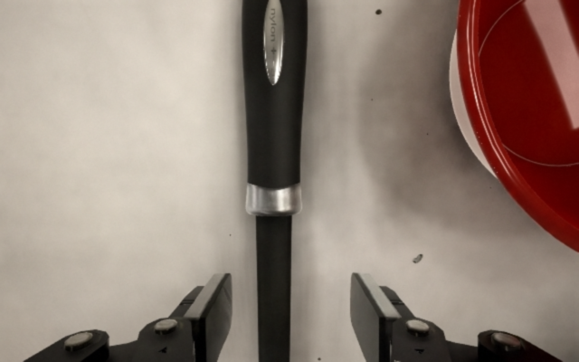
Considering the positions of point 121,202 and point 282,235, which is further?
point 121,202

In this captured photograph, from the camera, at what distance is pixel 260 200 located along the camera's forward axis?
122 millimetres

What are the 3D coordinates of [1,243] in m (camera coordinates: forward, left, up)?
(0.151, 0.145, -0.032)

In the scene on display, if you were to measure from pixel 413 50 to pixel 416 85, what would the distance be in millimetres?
17

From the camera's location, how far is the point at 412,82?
5.94 inches

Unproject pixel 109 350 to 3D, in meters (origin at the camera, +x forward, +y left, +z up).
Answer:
(0.075, 0.045, -0.042)

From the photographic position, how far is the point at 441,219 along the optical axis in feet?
0.507

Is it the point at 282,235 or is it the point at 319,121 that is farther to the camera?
the point at 319,121

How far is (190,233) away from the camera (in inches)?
6.02

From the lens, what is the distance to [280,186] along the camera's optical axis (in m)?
0.122

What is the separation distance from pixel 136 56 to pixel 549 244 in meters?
0.231

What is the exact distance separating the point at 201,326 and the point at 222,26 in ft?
0.436

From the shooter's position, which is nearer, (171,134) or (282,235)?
(282,235)

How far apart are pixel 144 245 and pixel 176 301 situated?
33 mm

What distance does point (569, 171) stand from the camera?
14.8 cm

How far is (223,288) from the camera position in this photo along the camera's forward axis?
105 millimetres

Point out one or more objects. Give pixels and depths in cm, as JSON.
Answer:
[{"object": "black utensil", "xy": [270, 162], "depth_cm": 12.2}]

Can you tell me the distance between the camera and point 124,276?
0.503ft
